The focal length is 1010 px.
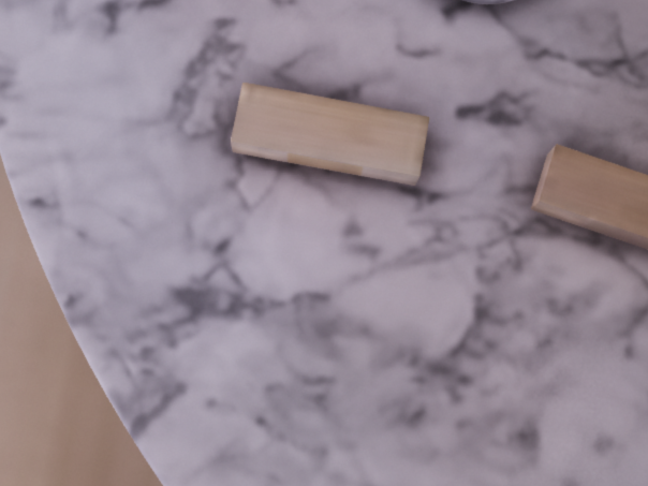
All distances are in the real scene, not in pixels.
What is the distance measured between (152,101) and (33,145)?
0.164ft

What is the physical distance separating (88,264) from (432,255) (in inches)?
5.35

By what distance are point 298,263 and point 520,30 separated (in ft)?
0.452

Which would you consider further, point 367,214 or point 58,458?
point 58,458

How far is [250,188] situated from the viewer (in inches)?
16.02

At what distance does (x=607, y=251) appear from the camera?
1.335 feet

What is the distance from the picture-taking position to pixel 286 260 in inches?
15.81

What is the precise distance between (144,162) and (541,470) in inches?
7.81

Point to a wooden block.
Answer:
(614, 212)

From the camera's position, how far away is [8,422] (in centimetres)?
111.3

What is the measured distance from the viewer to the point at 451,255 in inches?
15.92

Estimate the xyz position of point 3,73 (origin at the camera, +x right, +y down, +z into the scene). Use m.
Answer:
(-0.129, -0.068, 0.413)

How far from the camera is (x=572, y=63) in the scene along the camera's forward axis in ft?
1.388

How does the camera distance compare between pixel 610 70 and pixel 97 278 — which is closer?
pixel 97 278

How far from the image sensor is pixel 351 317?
1.305 feet

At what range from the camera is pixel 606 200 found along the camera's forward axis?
395 mm

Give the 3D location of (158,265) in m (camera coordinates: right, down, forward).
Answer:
(-0.065, 0.009, 0.399)

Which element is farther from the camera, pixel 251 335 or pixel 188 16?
pixel 188 16
